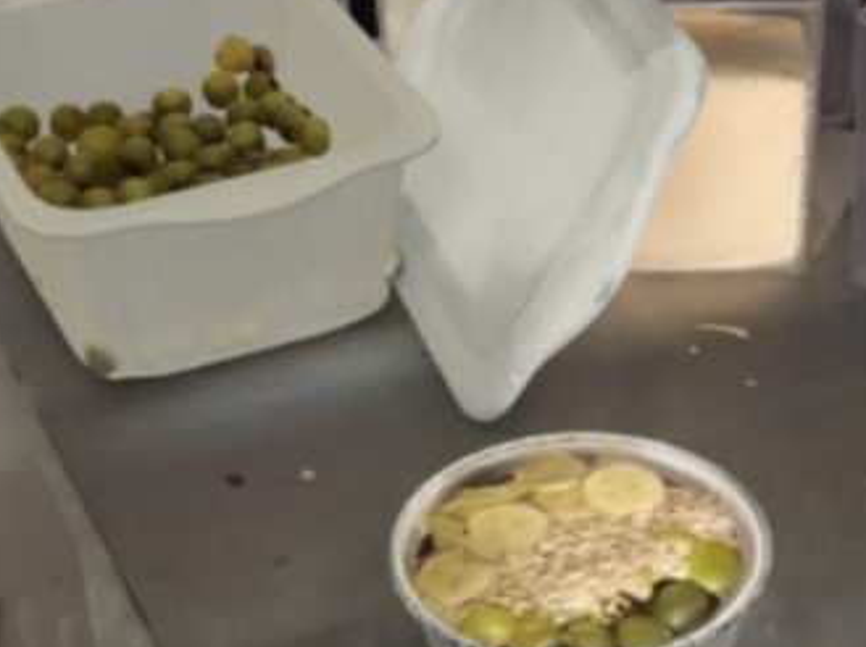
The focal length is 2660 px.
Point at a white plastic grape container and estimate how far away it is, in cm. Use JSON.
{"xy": [114, 266], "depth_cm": 109.6}
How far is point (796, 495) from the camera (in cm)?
107.7
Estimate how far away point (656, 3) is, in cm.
107.6
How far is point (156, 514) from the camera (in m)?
1.080
